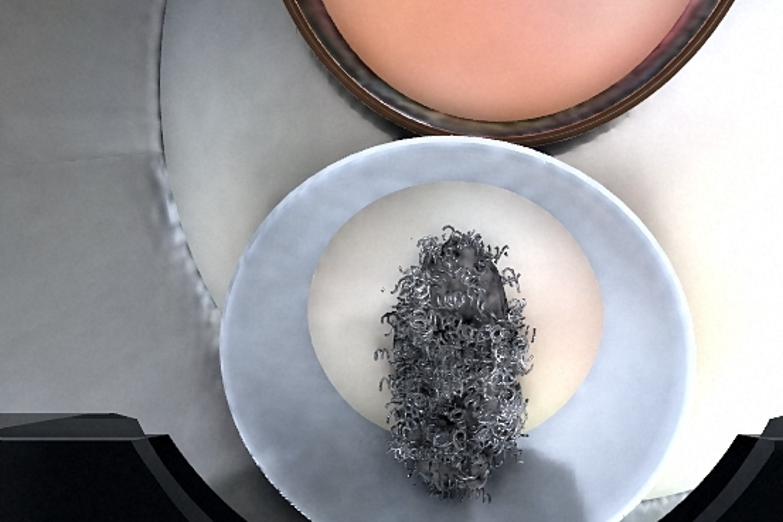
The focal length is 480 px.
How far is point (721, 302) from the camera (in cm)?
16.4
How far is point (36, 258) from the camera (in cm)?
12.2
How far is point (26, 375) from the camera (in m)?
0.118
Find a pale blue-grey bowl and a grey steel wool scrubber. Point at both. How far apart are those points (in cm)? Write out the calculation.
Pale blue-grey bowl: at (654, 367), depth ≈ 14.8 cm
Grey steel wool scrubber: at (459, 423), depth ≈ 15.8 cm
Gap in the image plane ≈ 6.4 cm
Depth gap = 15.8 - 14.8 = 1.0 cm
Total distance = √(gap in the image plane² + depth gap²) = √(6.4² + 1.0²) = 6.5 cm
